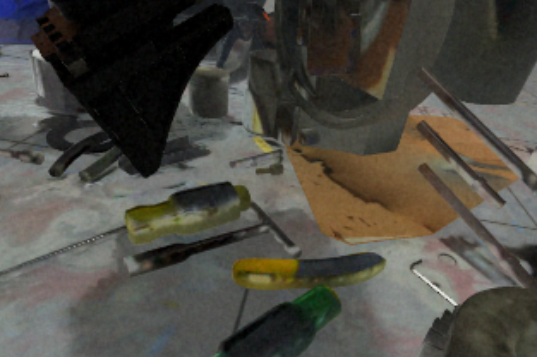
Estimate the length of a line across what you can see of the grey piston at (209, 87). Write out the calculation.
Physical span: about 7.2 cm
Endpoints: (209, 67), (209, 118)
Span in pixels = 118 - 67 = 51 px
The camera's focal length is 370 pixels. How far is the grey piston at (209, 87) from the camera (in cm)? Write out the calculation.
Depth = focal length * physical span / span in pixels = 370 * 7.2 / 51 = 52.2 cm
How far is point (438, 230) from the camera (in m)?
0.380
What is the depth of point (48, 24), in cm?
21.3
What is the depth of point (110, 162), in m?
0.391
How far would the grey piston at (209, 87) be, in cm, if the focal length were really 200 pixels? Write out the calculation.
Depth = focal length * physical span / span in pixels = 200 * 7.2 / 51 = 28.2 cm
